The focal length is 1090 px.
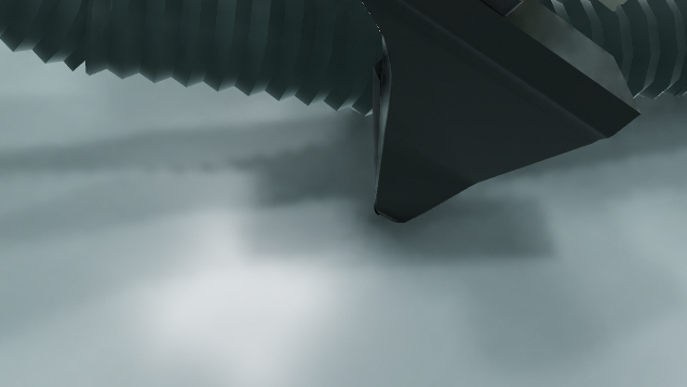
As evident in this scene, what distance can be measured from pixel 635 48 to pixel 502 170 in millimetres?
65

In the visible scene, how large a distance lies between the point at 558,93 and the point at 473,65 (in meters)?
0.023

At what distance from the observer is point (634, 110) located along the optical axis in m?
0.267

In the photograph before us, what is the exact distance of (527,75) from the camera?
253 millimetres

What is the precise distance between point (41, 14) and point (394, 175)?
0.103 metres

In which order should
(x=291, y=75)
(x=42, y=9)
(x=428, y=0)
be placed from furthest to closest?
(x=291, y=75) → (x=42, y=9) → (x=428, y=0)

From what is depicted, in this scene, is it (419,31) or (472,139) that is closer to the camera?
(419,31)

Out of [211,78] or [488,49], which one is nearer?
[488,49]

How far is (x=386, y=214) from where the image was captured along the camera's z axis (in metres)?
0.318

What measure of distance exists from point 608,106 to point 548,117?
0.015 m

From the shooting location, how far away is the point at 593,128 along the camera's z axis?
27.0 centimetres

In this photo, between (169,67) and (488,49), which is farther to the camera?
(169,67)

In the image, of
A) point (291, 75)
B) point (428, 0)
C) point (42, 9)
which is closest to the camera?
point (428, 0)

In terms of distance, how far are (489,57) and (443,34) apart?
0.013 metres

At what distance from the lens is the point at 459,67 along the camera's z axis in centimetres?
25.2

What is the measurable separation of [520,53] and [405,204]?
78 mm

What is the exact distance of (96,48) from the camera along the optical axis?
0.293 meters

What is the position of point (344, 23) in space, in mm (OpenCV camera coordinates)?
(0, -48, 307)

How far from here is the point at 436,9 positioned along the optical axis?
0.234 meters

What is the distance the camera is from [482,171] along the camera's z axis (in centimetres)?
29.8

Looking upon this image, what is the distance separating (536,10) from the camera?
259mm

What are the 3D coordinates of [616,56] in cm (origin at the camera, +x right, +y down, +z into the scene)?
(8.1, -4.1, 32.2)

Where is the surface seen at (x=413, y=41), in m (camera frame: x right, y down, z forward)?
(0.016, -0.034, 0.245)
